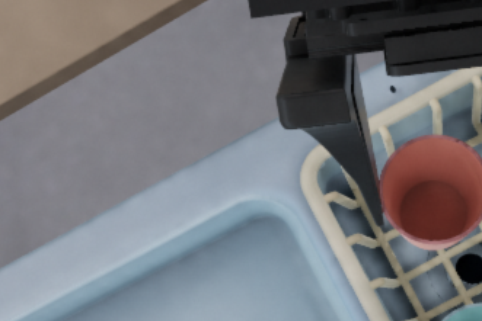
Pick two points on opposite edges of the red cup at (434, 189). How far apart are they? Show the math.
True size ≈ 4.4 cm
Edge pixels: (395, 229), (474, 150)
Apparent size = √((474 − 395)² + (229 − 150)²) = 112 px
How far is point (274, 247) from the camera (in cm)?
56.5
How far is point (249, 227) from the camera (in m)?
0.568
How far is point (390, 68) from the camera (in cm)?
28.1
